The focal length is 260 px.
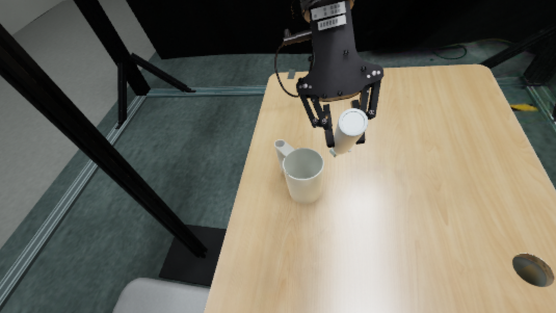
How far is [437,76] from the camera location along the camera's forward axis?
2.413 feet

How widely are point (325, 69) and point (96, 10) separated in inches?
69.43

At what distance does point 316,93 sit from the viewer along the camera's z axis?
28.8cm

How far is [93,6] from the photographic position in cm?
143.7

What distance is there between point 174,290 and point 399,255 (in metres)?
0.650

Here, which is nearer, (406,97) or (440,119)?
(440,119)

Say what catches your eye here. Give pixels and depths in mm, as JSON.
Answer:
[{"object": "white cup", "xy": [302, 163], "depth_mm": 543}]

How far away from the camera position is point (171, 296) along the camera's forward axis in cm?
75.6

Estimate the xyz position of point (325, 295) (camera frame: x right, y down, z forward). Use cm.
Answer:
(7.7, 22.9, 43.1)

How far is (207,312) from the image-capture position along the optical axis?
43.4 centimetres

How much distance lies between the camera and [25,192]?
1.458 meters

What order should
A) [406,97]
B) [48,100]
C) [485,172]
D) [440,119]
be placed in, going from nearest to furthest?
[48,100]
[485,172]
[440,119]
[406,97]

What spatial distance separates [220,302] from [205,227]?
76.8cm

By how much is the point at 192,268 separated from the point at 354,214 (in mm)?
818

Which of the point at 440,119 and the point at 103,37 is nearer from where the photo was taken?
the point at 440,119

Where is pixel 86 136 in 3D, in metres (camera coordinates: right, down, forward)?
(-0.395, -0.040, 0.517)

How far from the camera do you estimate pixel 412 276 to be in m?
0.437

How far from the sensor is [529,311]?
39.3 cm
